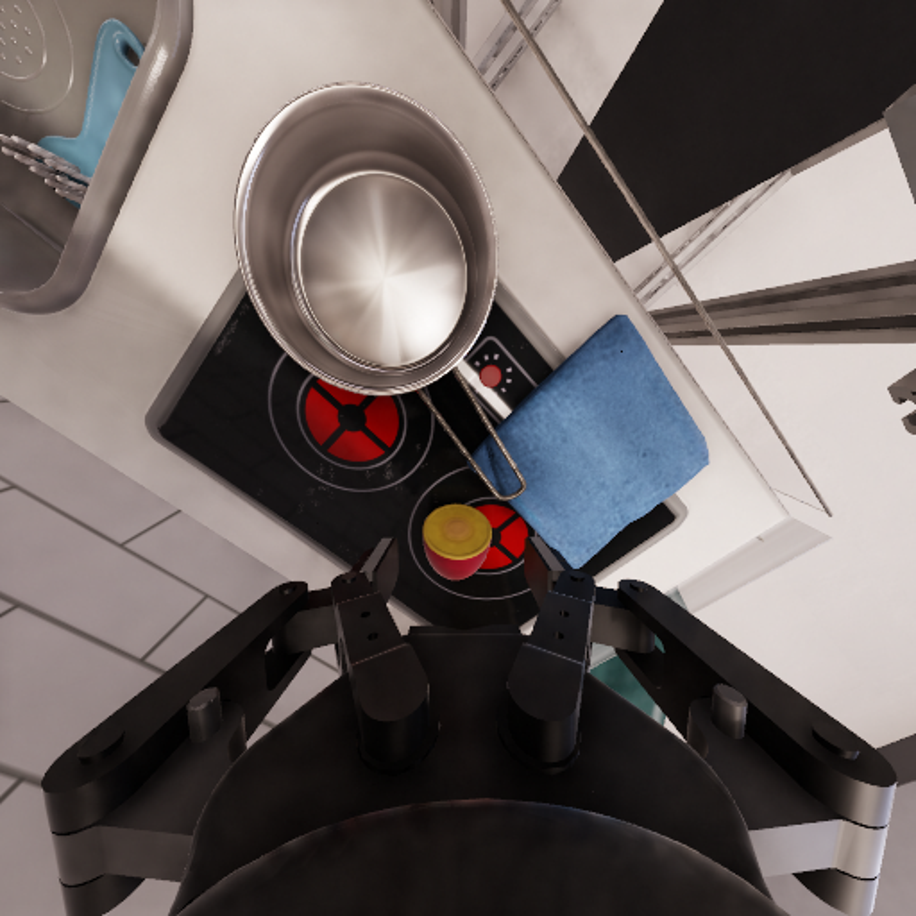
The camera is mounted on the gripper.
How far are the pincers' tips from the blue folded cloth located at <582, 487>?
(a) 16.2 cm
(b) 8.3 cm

(b) 8.3 cm

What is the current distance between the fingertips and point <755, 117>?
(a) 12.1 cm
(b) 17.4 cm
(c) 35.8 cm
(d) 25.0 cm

(c) 35.8 cm

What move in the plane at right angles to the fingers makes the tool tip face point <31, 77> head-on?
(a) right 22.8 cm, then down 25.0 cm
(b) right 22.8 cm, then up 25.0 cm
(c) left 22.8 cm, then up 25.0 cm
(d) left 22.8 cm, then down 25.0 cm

(c) left 22.8 cm, then up 25.0 cm

